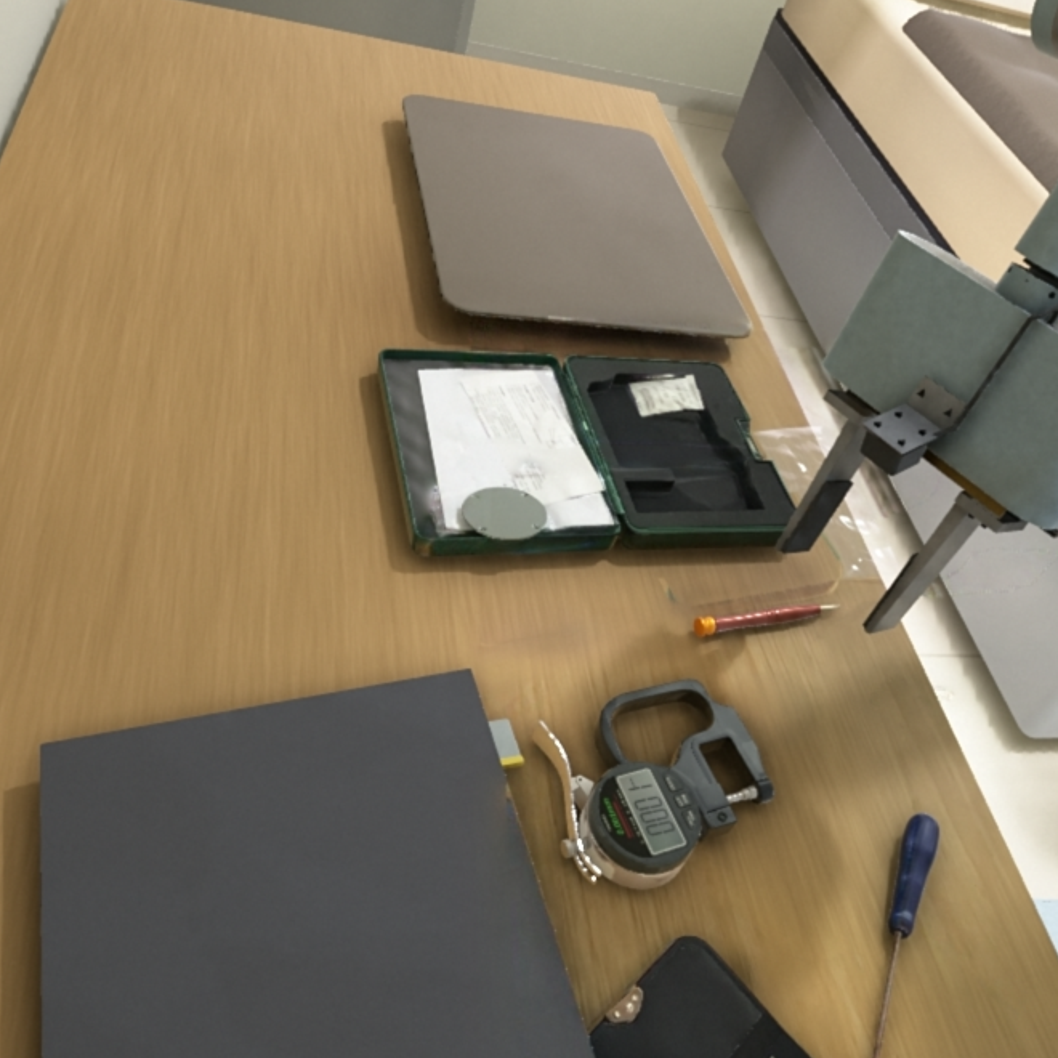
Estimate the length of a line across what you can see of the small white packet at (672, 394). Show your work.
Real size: about 4.9 cm
Edges: (635, 400), (698, 391)
Size in the image = sqrt((698 - 635)^2 + (400 - 391)^2) = 64 px
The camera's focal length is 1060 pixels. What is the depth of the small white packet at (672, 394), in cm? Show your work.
Depth = focal length * real size / size in the image = 1060 * 4.9 / 64 = 81.2 cm
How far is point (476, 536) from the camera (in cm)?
63.0
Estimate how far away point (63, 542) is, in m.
0.560
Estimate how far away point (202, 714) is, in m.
0.512
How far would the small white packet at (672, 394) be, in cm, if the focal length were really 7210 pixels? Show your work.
Depth = focal length * real size / size in the image = 7210 * 4.9 / 64 = 552.0 cm
